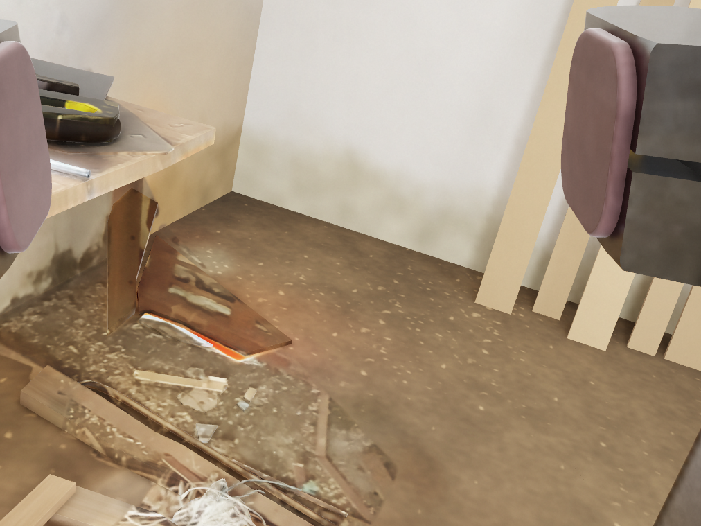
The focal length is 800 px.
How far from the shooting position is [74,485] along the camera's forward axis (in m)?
1.510

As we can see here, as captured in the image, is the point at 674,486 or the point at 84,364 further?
the point at 84,364

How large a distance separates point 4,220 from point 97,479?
1.645m

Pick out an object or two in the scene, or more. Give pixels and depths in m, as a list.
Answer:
- black staple gun (62,124): 0.594 m
- pale beige flat fragment (190,399): 1.941 m
- pale wooden strip (213,384): 2.006 m
- long plank (63,407): 1.752 m
- long brown rod (123,398): 1.867 m

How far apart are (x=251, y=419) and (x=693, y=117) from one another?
74.24 inches

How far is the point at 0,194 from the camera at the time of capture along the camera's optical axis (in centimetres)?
11.3

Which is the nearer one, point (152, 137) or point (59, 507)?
point (152, 137)

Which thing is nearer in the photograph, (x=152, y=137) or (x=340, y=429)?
(x=152, y=137)

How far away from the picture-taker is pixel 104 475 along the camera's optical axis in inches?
64.58

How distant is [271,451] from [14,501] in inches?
22.25

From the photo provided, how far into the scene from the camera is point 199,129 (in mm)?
723

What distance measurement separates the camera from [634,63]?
0.114 m

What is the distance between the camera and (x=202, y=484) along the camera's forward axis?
162.9 cm

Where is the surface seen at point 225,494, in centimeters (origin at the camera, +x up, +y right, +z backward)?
(-45.4, -24.6, -156.0)

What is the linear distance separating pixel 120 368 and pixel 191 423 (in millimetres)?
274

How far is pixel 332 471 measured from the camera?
182.0 cm

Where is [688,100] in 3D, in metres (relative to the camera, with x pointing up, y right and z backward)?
(0.021, 0.045, -0.108)

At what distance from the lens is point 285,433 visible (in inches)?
75.18
